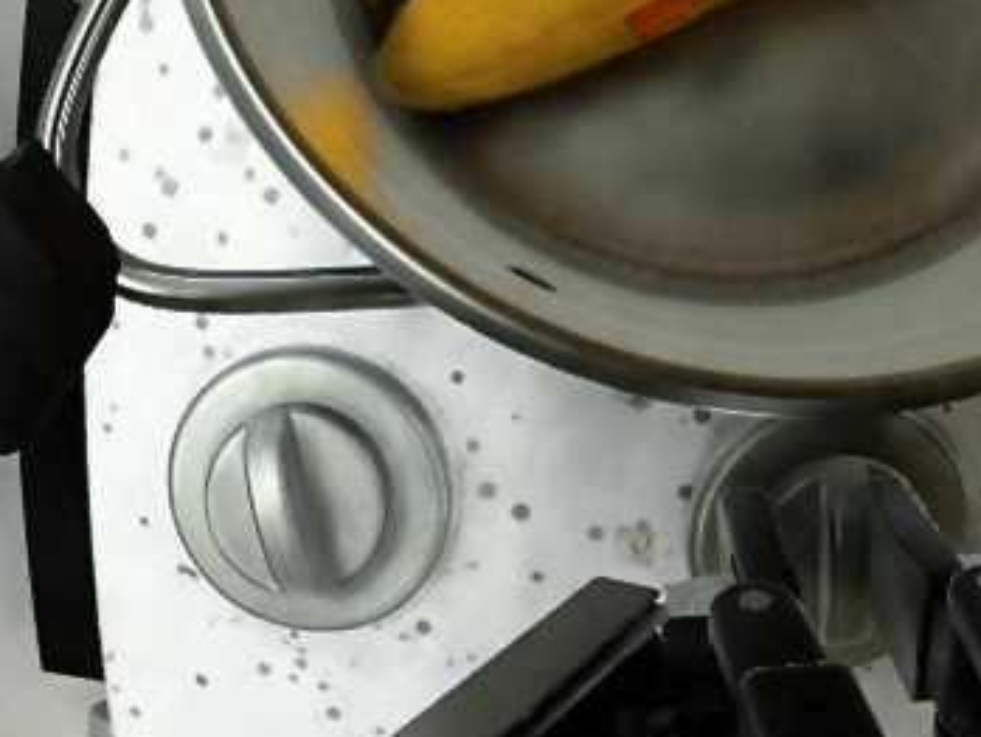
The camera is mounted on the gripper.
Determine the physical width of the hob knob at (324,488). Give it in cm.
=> 3.3
